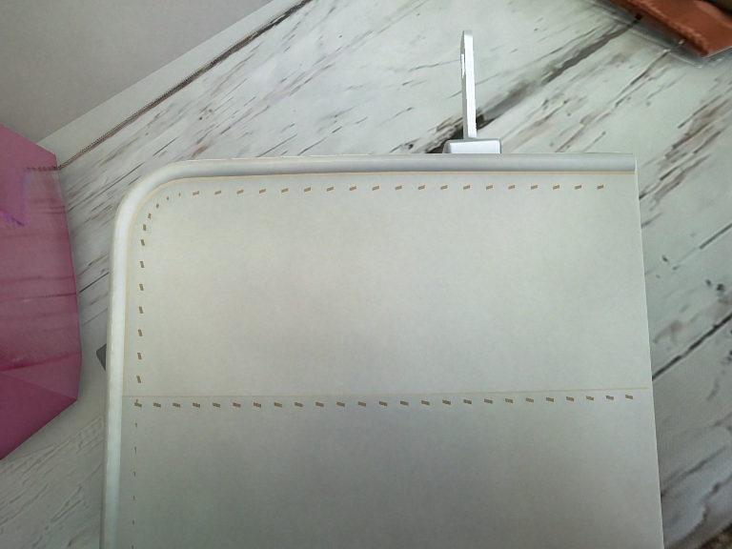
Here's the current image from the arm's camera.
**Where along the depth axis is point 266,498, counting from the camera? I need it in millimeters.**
76 mm from the camera.

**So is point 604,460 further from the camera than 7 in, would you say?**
No.

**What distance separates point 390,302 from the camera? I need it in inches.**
Approximately 3.1 in.

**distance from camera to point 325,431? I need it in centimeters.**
That's 7.7 cm.

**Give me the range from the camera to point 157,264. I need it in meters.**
It's 0.082 m away.

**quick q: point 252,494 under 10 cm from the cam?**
Yes.

